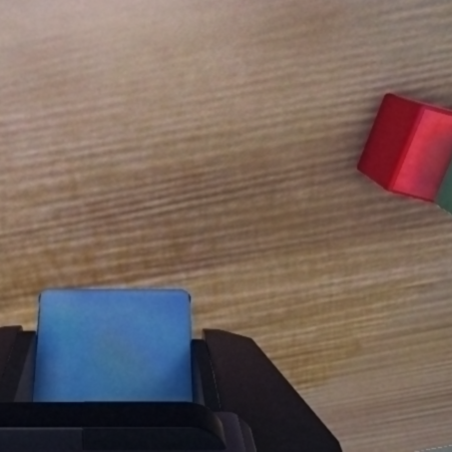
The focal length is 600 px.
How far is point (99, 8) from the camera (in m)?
0.20
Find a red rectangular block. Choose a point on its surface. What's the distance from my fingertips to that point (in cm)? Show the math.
Where the fingertips would meet: pixel (115, 374), depth ≈ 12.1 cm
Red rectangular block: pixel (424, 140), depth ≈ 18.7 cm
Forward = object depth − fingertip depth = 18.7 − 12.1 = 6.6 cm
Right of the fingertips ≈ 9.4 cm
Down from the fingertips ≈ -5.6 cm
Straight-line distance = √(forward² + right² + down²) = √(6.6² + 9.4² + (-5.6)²) = 12.8 cm
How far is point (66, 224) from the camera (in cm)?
22.8
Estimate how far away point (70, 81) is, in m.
0.21
